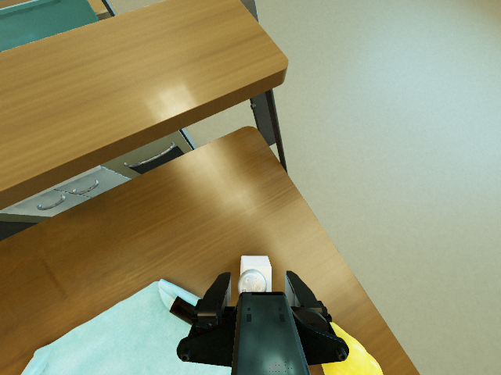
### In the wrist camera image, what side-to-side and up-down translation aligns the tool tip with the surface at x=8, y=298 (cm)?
30.1 centimeters left, then 4.4 centimeters down

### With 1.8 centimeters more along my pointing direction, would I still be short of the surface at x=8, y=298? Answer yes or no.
yes

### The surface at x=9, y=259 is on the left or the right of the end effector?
left

